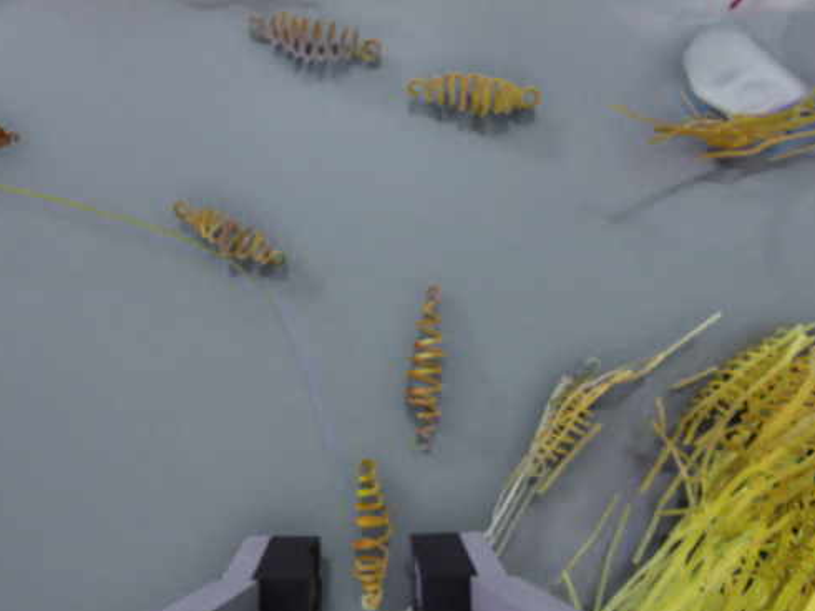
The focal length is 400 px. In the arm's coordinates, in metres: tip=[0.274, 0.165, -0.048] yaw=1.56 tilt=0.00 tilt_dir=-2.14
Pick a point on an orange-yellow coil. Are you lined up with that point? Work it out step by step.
Orange-yellow coil: pixel (356, 545)
Spot straight below the gripper: (365, 539)
Offset right in the picture ≈ -0.003 m
Offset up in the picture ≈ 0.001 m
Picture right, in the arm's axes = (cos(yaw), sin(yaw)) = (cos(1.56), sin(1.56)) = (0.011, 1.000)
Picture up, in the arm's axes = (-sin(yaw), cos(yaw)) = (-1.000, 0.011)
Move = offset right · picture right + offset up · picture up = -0.003 · (0.011, 1.000) + 0.001 · (-1.000, 0.011) = (-0.001, -0.003) m
New position = tip + move = (0.274, 0.165) + (-0.001, -0.003) = (0.273, 0.162) m
Distance to move = √((-0.001)² + (-0.003)²) = 0.003 m
Lined up (within 0.02 m)? 0.003 < 0.02, so yes
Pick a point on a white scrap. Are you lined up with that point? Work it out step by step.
White scrap: pixel (751, 98)
Spot straight below the gripper: (365, 539)
Offset right in the picture ≈ 0.092 m
Offset up in the picture ≈ 0.102 m
Picture right, in the arm's axes = (cos(yaw), sin(yaw)) = (cos(1.56), sin(1.56)) = (0.011, 1.000)
Picture up, in the arm's axes = (-sin(yaw), cos(yaw)) = (-1.000, 0.011)
Move = offset right · picture right + offset up · picture up = 0.092 · (0.011, 1.000) + 0.102 · (-1.000, 0.011) = (-0.101, 0.093) m
New position = tip + move = (0.274, 0.165) + (-0.101, 0.093) = (0.173, 0.258) m
Distance to move = √((-0.101)² + 0.093²) = 0.137 m
Lined up (within 0.02 m)? 0.137 ≥ 0.02, so no
